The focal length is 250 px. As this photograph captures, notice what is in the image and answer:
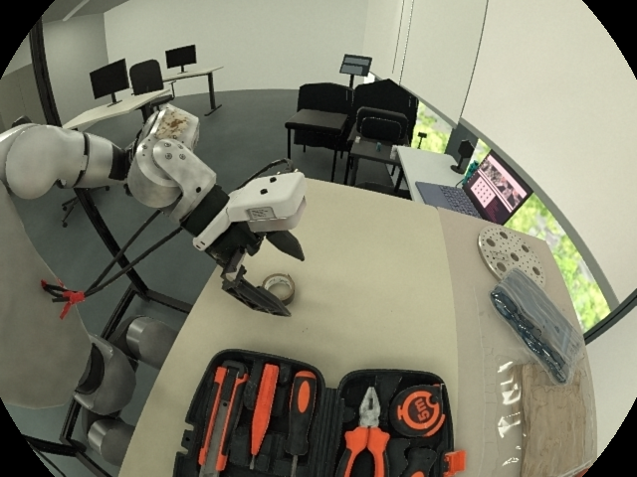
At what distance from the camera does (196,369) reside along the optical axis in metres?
0.254

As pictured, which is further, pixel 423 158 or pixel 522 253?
pixel 423 158

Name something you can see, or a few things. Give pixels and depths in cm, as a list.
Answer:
- bagged blue-grey cloth (528, 310): 29.2 cm
- black tape roll (283, 279): 35.2 cm
- silver round metal plate (501, 255): 41.8 cm

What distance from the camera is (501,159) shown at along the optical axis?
2.236 ft

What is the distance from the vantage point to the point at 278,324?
0.313 metres

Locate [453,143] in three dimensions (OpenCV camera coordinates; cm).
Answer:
(80.6, -56.8, 123.8)

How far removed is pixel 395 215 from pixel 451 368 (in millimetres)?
320

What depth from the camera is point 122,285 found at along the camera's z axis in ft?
3.711

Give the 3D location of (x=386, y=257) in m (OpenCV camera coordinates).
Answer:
(0.117, 0.033, 0.410)

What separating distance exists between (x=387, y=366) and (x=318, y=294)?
0.142 m

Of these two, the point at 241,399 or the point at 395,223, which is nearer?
the point at 241,399

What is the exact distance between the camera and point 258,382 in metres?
0.232

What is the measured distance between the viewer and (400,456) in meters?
0.175

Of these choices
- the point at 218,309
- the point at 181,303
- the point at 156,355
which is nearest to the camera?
the point at 218,309

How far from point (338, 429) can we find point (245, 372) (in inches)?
4.79

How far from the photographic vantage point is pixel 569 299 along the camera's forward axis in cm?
34.5

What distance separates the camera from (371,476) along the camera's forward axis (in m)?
0.170

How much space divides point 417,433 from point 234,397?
0.659 ft
